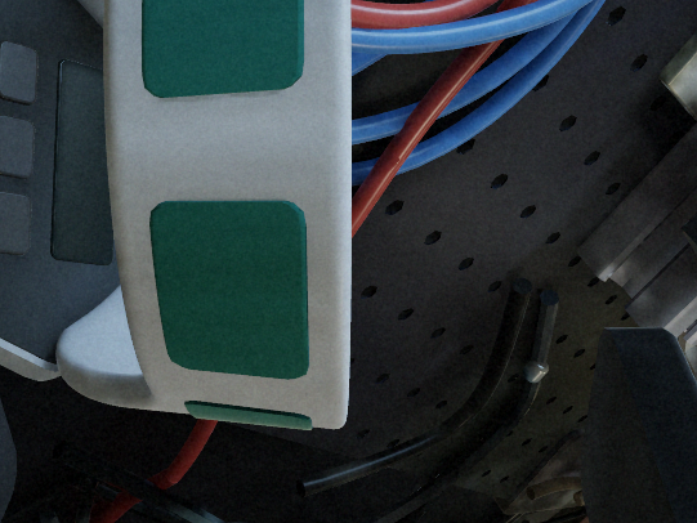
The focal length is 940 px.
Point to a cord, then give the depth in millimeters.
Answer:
[528,398], 392 millimeters

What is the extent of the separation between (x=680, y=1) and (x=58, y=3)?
0.166 meters

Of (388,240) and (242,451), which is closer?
(388,240)

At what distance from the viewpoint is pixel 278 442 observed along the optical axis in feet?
1.167

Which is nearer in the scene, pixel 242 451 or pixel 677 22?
pixel 677 22

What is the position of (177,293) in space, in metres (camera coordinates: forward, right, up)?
(0.102, -0.018, -0.003)

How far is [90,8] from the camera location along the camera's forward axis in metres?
0.166

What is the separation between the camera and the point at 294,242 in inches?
3.74

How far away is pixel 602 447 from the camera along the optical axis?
0.091 meters

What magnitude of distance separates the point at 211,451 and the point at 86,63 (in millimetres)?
198

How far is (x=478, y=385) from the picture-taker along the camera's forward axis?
36.0 centimetres

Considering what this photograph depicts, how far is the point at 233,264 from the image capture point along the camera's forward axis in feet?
0.322

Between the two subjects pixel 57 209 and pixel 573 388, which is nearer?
pixel 57 209

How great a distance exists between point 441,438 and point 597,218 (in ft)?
0.359

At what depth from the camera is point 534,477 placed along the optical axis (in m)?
0.493

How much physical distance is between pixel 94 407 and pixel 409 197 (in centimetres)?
11.2

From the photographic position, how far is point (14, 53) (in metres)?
0.154

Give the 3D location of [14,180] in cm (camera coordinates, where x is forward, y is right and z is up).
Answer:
(15.3, -5.4, 1.3)
